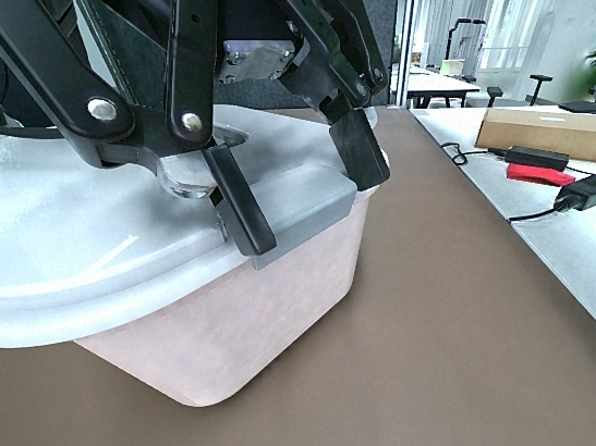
- If I'm looking through this camera, how far away is the surface at (283, 386), in m?
- That's 0.202 meters.
- How far is the surface at (63, 239) from where the picture was taken, in m?
- About 0.114 meters.
- Give me the range from the camera to the surface at (71, 348). Answer in m.
- Somewhere near 0.270 meters.
